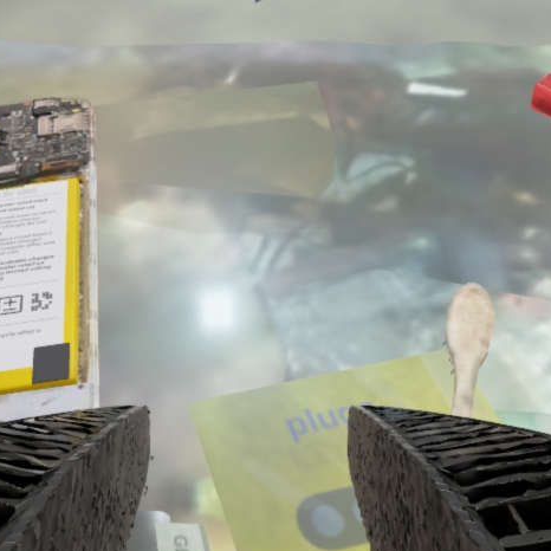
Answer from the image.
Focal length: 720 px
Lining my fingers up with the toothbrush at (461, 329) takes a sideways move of 6 cm right.
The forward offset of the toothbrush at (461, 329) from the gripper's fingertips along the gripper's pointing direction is 8 cm.
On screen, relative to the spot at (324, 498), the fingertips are higher.
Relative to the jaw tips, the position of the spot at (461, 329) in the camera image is higher.
